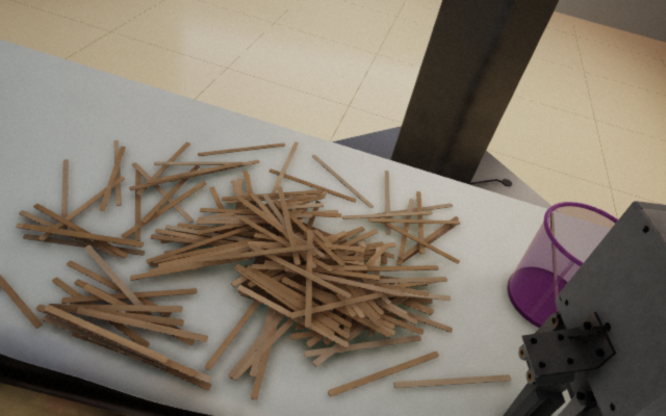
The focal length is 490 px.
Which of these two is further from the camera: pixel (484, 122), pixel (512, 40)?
pixel (484, 122)
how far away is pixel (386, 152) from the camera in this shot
130.3 centimeters
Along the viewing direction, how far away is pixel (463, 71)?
85.4 centimeters
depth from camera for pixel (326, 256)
46.6 centimeters
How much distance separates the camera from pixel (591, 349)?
28.9 centimeters
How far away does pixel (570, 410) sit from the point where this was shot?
31.0 centimeters
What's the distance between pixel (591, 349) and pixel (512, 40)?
65.6 centimeters
